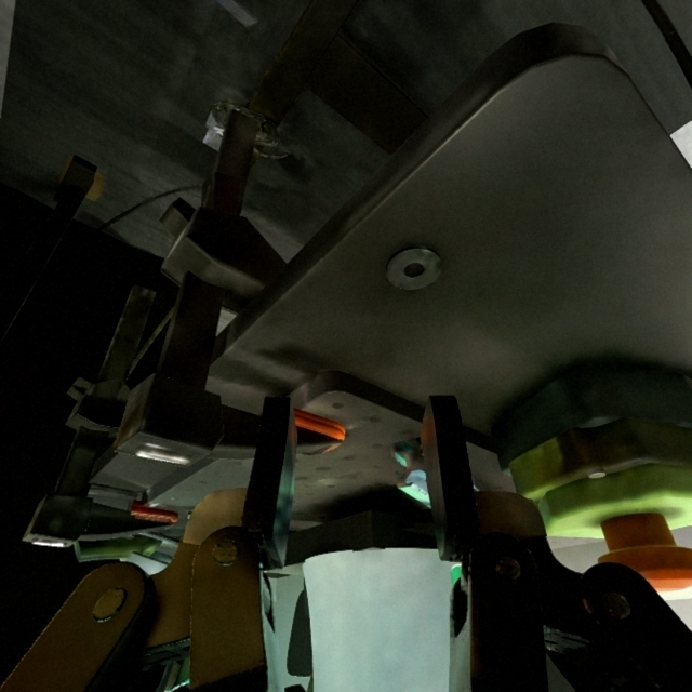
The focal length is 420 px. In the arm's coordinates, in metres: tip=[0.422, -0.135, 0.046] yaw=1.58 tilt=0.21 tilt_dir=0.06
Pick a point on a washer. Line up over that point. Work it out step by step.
Washer: at (397, 265)
Where the gripper would land: (355, 272)
Error right in the picture ≈ 0.014 m
Error up in the picture ≈ 0.006 m
Picture right, in the arm's axes = (cos(yaw), sin(yaw)) = (cos(1.58), sin(1.58)) = (-0.009, 1.000)
Picture up, in the arm's axes = (-sin(yaw), cos(yaw)) = (-1.000, -0.009)
Move = error right × picture right + error up × picture up = 0.014 × (-0.009, 1.000) + 0.006 × (-1.000, -0.009) = (-0.006, 0.014) m
New position = tip + move = (0.422, -0.135) + (-0.006, 0.014) = (0.416, -0.121) m
Length of the move = √((-0.006)² + 0.014²) = 0.015 m
Lined up to begin with (within 0.02 m)? 0.015 < 0.02, so yes
